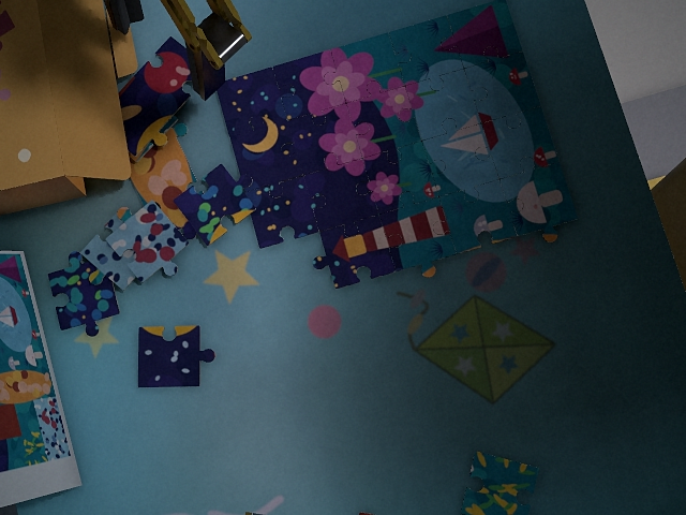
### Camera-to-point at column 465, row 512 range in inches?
26.7

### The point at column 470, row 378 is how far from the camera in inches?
27.4

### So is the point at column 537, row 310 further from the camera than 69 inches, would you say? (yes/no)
No

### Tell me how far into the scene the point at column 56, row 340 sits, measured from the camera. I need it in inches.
28.3

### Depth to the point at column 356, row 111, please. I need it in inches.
28.7

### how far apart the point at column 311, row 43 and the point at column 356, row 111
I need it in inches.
2.6

